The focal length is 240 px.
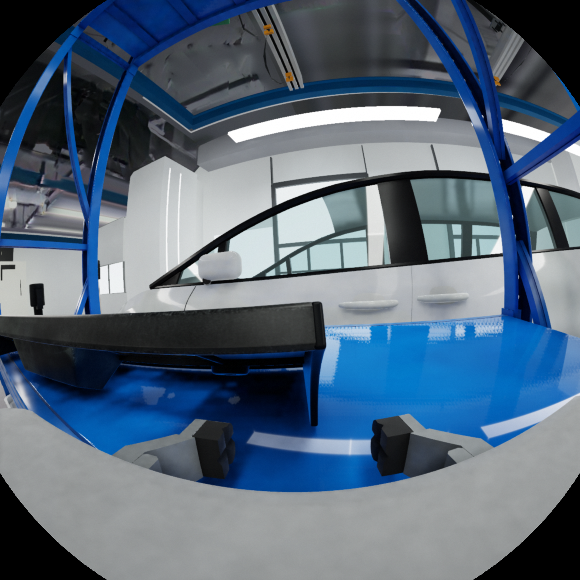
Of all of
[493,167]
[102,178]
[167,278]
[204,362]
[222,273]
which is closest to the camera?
[204,362]

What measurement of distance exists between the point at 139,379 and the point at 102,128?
1.025 meters

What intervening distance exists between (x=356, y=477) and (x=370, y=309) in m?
0.780

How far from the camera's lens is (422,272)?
843 millimetres

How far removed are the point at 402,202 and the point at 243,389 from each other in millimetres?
1071

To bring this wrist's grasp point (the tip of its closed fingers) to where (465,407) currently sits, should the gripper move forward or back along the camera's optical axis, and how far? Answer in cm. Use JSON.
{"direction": "forward", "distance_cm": 3.1}

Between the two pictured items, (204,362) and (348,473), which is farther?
(204,362)

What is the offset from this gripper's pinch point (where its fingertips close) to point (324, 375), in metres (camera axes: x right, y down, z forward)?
(0.026, 0.019, 0.122)

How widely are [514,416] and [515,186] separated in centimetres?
48.1

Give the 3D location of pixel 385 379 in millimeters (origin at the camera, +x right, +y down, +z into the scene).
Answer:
(81, 76, 180)

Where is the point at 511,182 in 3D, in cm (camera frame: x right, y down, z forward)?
(44.0, -21.3, 28.6)

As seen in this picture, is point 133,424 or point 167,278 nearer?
point 133,424

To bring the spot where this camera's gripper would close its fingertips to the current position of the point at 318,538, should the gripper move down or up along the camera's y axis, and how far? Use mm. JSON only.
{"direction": "up", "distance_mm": 23}

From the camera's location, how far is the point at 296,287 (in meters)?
0.969

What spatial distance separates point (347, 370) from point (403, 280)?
755 millimetres

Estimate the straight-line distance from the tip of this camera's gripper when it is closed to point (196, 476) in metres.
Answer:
0.043

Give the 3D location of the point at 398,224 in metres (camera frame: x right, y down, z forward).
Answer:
(0.477, -0.291, 0.941)

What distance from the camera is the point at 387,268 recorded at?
0.902 meters

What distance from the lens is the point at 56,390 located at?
0.131m

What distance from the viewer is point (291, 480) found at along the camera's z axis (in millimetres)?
81

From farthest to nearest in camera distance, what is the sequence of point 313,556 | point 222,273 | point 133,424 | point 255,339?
1. point 222,273
2. point 133,424
3. point 255,339
4. point 313,556

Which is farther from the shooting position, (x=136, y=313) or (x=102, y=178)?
(x=102, y=178)

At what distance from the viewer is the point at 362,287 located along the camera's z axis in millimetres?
885

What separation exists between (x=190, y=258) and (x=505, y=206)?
50.70 inches

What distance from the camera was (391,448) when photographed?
60 mm

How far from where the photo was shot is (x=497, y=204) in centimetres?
32.0

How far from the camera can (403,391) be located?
0.153 m
